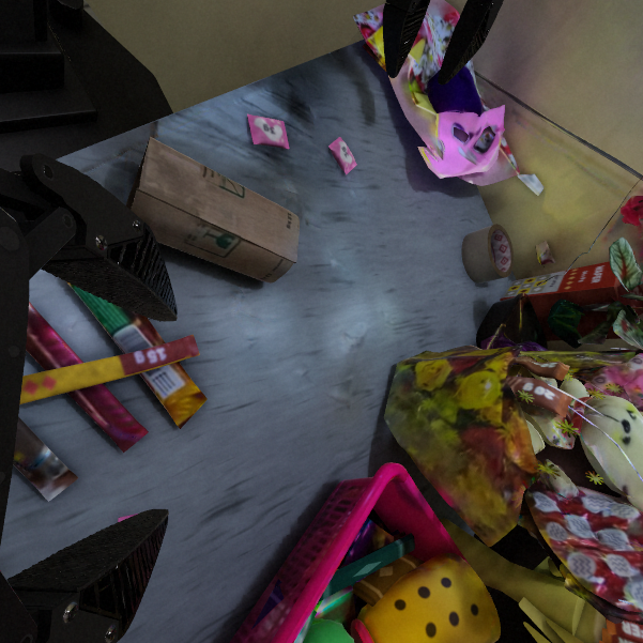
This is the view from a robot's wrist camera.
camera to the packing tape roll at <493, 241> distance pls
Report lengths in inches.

~26.1 in

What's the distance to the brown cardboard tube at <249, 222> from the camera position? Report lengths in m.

~0.310 m

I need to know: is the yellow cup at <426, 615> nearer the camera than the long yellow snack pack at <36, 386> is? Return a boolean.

false

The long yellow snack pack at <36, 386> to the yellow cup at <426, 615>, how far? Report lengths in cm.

~39.4 cm

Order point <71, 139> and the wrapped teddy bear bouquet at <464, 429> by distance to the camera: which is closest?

the wrapped teddy bear bouquet at <464, 429>

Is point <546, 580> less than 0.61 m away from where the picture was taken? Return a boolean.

true

